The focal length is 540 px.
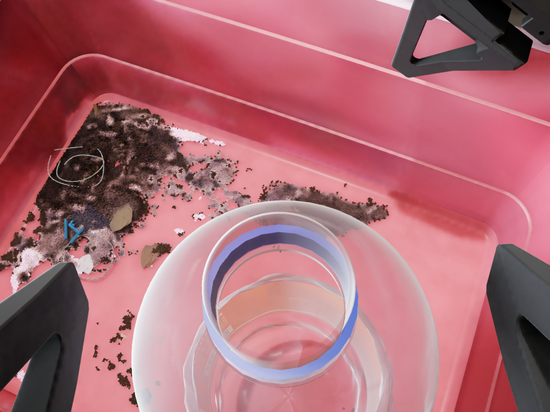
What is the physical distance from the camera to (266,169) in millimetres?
522

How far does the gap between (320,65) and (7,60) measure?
25.6cm

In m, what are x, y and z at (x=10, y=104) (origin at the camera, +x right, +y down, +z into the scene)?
(-0.224, -0.087, 0.457)

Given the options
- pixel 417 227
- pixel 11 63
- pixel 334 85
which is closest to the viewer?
pixel 334 85

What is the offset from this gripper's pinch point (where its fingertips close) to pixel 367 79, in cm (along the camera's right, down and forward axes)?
(6.5, -10.7, 27.6)

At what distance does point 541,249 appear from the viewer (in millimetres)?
397

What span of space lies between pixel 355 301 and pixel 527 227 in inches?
15.02

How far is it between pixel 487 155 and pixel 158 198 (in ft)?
0.964

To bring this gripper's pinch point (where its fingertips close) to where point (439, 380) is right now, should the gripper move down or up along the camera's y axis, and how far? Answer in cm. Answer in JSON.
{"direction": "down", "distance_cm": 12.9}

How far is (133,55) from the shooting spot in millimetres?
485

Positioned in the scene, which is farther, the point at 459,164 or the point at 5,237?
the point at 5,237

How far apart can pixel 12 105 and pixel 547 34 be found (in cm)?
40.9

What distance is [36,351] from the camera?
0.313 feet

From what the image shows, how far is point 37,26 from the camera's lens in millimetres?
454

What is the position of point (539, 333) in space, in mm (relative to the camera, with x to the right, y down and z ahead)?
(51, 24, 103)

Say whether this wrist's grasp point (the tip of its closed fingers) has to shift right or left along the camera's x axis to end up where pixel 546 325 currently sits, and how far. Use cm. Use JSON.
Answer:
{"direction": "right", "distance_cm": 4.4}

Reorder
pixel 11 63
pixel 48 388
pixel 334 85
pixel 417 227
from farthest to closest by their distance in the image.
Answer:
pixel 417 227 > pixel 11 63 > pixel 334 85 > pixel 48 388

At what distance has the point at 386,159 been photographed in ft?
1.536

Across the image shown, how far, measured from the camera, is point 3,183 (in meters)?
0.475

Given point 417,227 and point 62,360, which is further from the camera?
point 417,227

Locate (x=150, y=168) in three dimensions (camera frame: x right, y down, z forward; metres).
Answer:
(-0.120, -0.036, 0.516)

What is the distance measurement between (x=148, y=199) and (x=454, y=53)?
0.315 meters

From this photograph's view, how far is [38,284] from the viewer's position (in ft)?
0.330

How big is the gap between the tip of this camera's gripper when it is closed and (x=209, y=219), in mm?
392

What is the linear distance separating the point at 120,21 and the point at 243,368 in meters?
0.414

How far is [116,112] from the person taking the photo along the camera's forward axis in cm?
54.1
